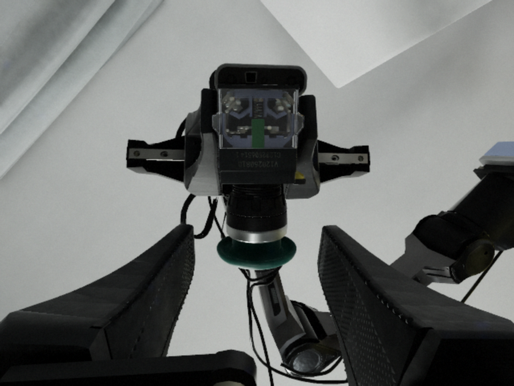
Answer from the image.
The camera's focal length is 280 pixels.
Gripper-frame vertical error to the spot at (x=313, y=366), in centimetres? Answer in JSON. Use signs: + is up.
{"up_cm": -31.4}

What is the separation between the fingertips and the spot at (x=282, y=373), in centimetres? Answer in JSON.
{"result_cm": 39.9}

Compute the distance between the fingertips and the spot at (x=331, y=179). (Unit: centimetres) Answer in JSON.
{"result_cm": 10.0}

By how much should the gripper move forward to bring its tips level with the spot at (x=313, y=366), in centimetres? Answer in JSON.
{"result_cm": 16.1}

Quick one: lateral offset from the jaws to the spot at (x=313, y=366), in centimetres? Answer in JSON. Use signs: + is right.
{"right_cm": 8.0}

